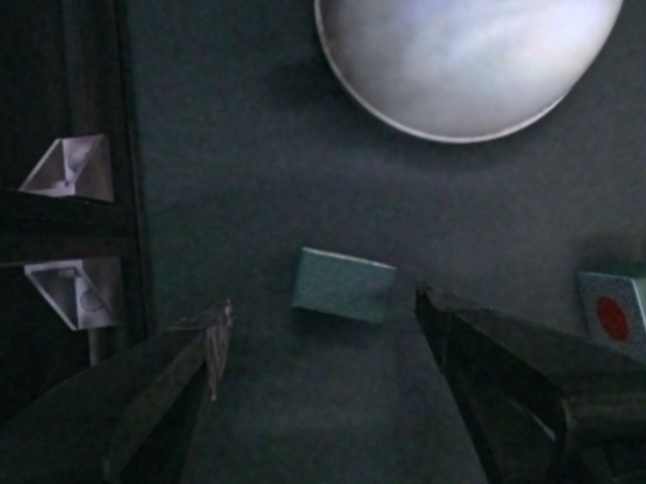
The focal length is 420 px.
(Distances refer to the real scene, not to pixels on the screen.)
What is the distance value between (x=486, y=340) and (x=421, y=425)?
0.366ft

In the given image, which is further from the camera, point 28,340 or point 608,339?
point 608,339

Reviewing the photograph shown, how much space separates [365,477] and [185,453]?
0.375 ft

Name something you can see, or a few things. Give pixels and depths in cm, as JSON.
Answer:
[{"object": "green block", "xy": [359, 280], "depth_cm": 15.6}]

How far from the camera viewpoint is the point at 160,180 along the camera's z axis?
0.193 m

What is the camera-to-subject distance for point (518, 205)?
0.193 meters

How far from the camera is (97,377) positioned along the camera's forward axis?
0.292 feet

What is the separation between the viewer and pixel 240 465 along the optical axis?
0.635 feet

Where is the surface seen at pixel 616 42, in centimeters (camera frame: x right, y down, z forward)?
(13.8, -9.4, 19.3)

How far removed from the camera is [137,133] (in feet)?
0.638

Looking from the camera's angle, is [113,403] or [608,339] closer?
[113,403]

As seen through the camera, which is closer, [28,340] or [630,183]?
[28,340]

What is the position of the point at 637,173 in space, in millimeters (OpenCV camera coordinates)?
(145, -32, 193)

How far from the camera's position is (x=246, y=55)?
0.634 feet

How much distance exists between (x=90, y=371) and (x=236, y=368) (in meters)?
0.106

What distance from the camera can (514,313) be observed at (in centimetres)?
19.3

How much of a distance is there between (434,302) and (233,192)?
10.6 centimetres

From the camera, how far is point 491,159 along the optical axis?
193mm
